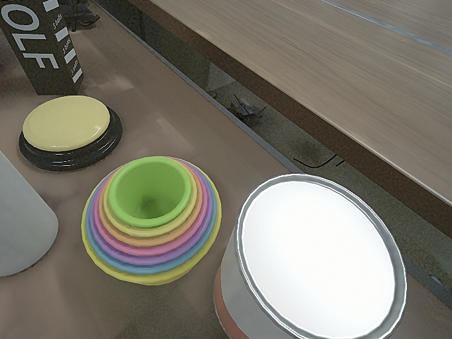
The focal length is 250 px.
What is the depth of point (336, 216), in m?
0.107
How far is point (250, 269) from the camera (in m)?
0.090
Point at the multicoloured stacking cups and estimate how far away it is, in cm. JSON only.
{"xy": [160, 183], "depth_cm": 16.3}
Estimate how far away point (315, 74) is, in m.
0.260
